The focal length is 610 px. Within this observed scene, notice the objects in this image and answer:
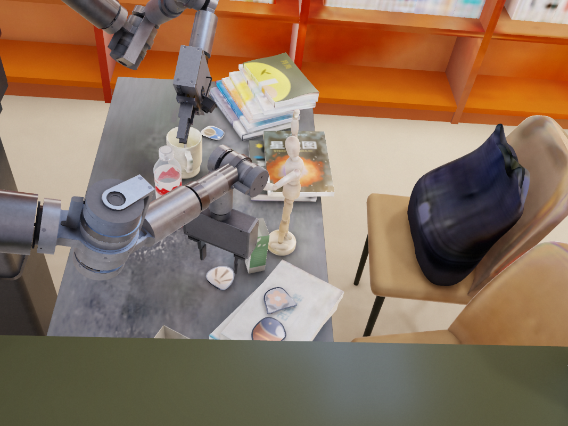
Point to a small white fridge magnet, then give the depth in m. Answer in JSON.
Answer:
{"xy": [222, 274], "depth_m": 1.384}

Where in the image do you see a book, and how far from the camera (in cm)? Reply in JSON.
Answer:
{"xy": [233, 96], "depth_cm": 175.7}

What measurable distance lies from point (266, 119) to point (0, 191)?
101.7cm

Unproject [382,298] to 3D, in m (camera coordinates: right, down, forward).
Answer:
(0.297, 0.259, 1.826)

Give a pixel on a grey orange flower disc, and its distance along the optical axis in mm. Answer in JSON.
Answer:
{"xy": [276, 296], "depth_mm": 1257}

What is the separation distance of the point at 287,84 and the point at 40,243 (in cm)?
107.5

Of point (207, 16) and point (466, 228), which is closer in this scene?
point (207, 16)

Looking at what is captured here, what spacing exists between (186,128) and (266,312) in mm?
405

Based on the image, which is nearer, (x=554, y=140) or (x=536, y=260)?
(x=536, y=260)

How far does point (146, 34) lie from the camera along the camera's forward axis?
148.3 cm

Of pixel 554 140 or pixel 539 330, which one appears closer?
pixel 539 330

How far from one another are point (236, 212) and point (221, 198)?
0.250 ft

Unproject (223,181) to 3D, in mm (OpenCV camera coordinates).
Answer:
(-103, -54, 1044)

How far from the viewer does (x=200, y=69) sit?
118.9cm

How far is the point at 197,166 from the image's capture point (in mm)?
1570

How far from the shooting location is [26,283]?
138.9 centimetres

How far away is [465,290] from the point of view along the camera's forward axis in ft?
5.79

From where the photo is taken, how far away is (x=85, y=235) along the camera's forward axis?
0.80m

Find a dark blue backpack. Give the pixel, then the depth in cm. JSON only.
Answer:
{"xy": [465, 196], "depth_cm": 171.1}

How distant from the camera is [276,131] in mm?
1676

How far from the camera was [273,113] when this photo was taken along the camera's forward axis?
1.69 m
